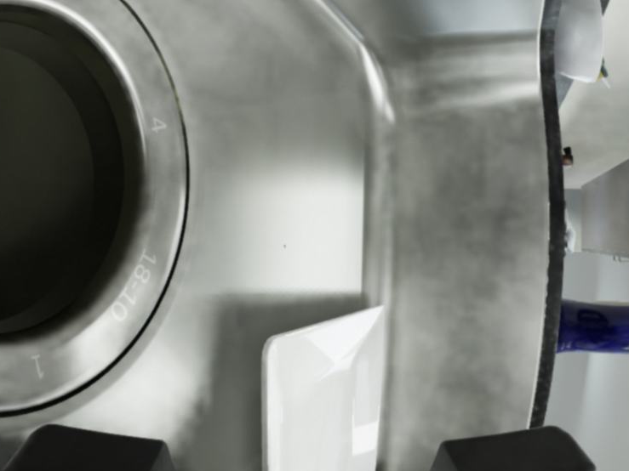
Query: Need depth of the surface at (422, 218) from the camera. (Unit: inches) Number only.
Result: 11.6
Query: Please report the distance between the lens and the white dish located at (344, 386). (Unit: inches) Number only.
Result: 9.7
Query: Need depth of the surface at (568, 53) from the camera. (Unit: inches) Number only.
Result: 10.8
